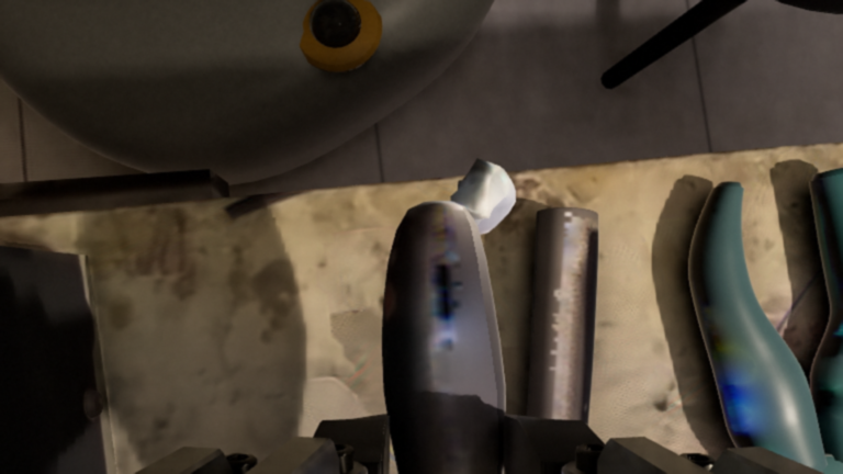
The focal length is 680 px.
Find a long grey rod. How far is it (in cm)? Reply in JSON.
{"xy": [568, 241], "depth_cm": 19.0}
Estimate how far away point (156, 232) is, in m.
0.201
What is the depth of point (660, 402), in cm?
20.5
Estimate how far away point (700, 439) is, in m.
0.205
